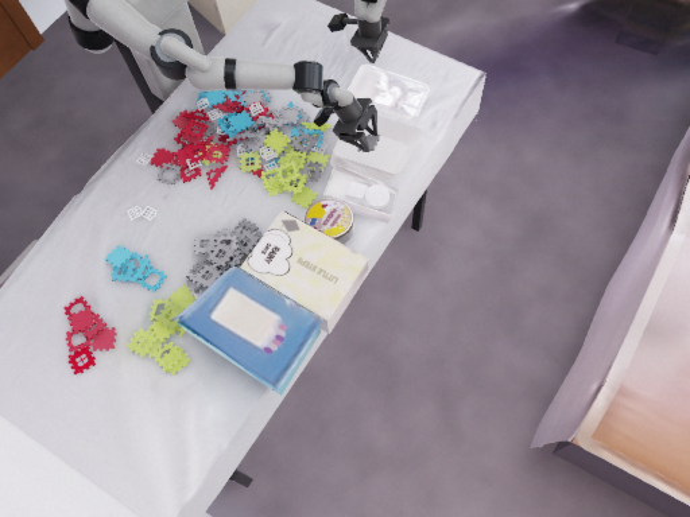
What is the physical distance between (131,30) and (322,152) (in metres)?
0.516

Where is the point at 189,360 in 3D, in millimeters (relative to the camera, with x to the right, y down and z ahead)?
(-337, 220, 1364)

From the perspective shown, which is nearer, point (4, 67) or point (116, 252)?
point (116, 252)

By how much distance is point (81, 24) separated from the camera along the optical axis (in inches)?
55.48

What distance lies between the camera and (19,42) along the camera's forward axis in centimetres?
269.1

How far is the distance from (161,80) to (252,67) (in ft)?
1.604

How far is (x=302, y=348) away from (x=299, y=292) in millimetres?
123

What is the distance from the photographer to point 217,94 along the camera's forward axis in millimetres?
1646

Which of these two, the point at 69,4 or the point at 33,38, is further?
the point at 33,38

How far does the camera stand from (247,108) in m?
1.606

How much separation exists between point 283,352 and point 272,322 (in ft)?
0.224

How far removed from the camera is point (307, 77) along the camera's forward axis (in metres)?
1.302

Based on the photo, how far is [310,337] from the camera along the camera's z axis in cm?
127.2

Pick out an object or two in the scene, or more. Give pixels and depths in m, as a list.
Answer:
- red window tile [76, 364]: 1.375 m
- blue box [268, 350]: 1.268 m
- white box [336, 179]: 1.513 m
- yellow shoebox [313, 265]: 1.346 m
- green tile [134, 342]: 1.385 m

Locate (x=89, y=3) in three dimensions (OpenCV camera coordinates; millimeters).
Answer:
(-525, -525, 1297)

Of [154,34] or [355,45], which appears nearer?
[154,34]

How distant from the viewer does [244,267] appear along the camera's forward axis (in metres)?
1.351

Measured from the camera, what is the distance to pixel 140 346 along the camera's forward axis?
1382 millimetres
